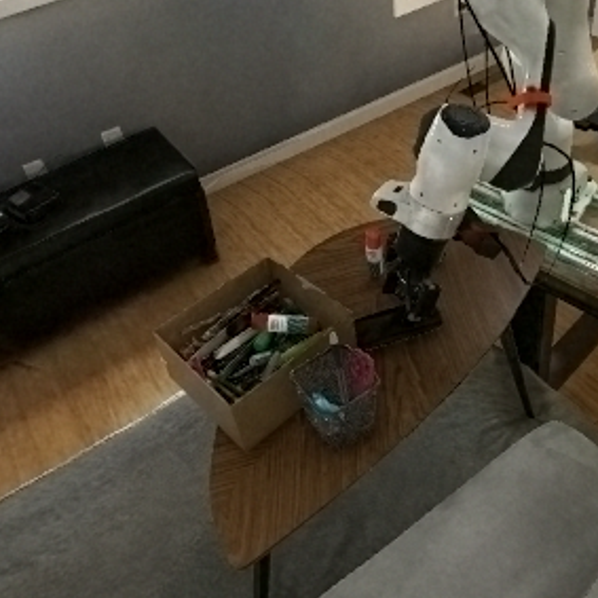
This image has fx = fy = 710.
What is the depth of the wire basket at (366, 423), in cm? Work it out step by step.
True size ~ 13.8 cm
Opposite edges: (315, 355), (366, 435)
Apparent size = sqrt((366 - 315)**2 + (435 - 355)**2) = 95 px
Depth = focal length * true size / apparent size = 710 * 13.8 / 95 = 103.1 cm
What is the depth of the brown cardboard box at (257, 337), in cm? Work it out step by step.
True size ~ 25.3 cm
Opposite edges: (194, 401), (312, 283)
Apparent size = sqrt((312 - 194)**2 + (401 - 283)**2) = 167 px
Depth = focal length * true size / apparent size = 710 * 25.3 / 167 = 107.6 cm
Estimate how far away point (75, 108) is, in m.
2.64
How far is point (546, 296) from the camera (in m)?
1.65
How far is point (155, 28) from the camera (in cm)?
265.2
